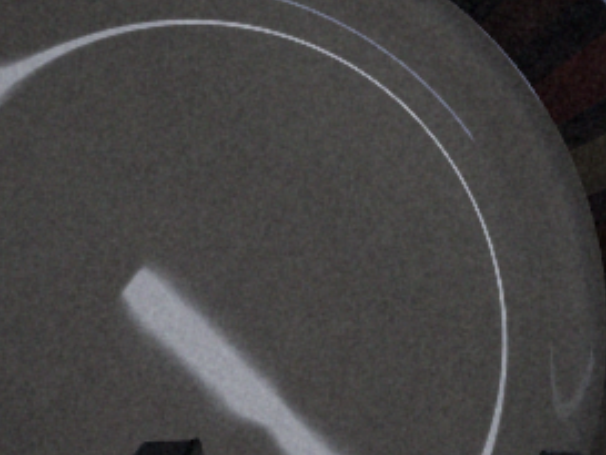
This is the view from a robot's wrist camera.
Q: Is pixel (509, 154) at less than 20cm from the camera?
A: nope
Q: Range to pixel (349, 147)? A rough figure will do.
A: Somewhere near 31cm.
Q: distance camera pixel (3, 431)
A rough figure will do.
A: Depth: 29cm.
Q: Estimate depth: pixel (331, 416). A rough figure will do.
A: It's roughly 31cm from the lens.
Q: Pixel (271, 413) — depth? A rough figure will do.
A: The camera is 30cm from pixel (271, 413).
